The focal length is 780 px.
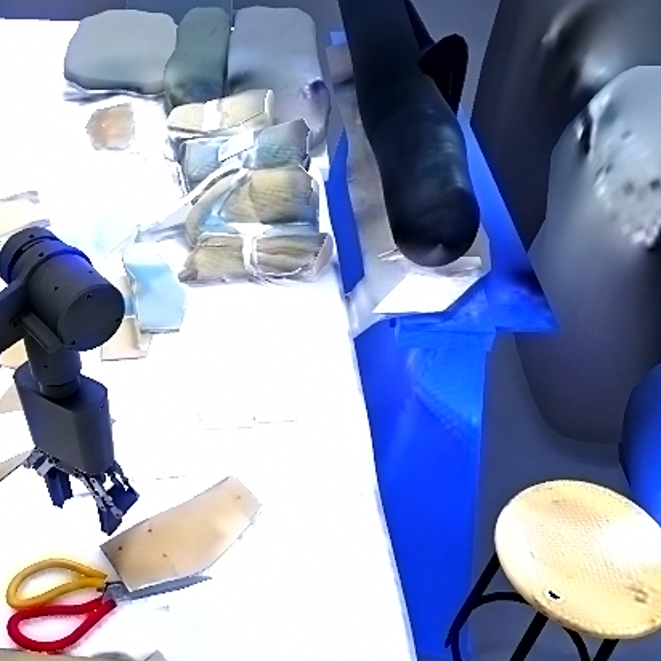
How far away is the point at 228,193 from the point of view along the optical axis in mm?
1279

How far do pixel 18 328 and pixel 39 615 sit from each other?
36.0 centimetres

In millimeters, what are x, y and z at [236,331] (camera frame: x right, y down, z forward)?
(-147, 3, 1169)

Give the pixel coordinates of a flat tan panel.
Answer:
(186, 549)

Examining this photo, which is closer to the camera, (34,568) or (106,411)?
(106,411)

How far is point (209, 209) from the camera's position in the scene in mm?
1296

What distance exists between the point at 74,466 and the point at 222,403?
1.036 feet

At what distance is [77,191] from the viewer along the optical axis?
1.406m

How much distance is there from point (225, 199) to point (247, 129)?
222mm

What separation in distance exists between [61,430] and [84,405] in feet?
0.154

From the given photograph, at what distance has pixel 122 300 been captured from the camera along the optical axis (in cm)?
59.6

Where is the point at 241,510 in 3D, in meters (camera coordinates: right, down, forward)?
(-0.111, 0.218, 0.919)

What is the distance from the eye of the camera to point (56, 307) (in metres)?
0.563

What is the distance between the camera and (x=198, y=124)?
4.683 ft

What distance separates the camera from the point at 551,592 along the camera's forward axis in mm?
1199

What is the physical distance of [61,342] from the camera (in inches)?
22.60
